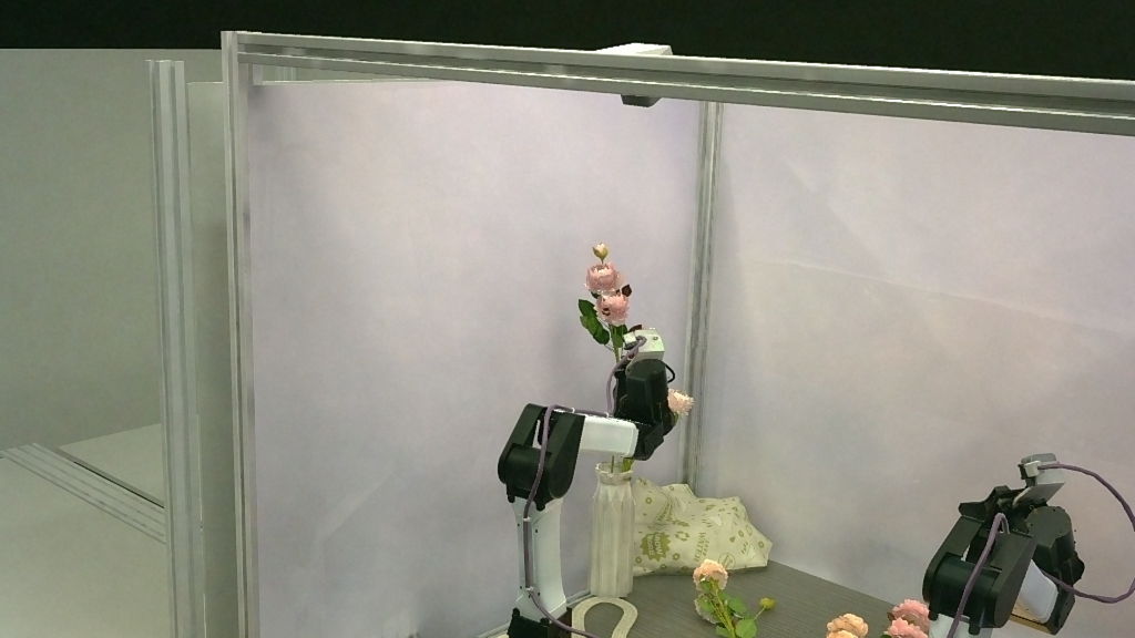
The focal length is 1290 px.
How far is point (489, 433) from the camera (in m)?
2.219
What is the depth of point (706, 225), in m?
2.527
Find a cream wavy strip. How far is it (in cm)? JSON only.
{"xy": [575, 616], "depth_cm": 226.3}
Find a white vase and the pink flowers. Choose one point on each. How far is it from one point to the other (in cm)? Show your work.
White vase: pixel (615, 520), depth ≈ 230.7 cm
Pink flowers: pixel (605, 290), depth ≈ 214.8 cm
Gap across the image ≈ 40.7 cm
Depth gap = 230.7 − 214.8 = 15.9 cm
Straight-line distance = √(gap across the image² + depth gap²) = √(40.7² + 15.9²) = 43.7 cm
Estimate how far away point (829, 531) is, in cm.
247.3
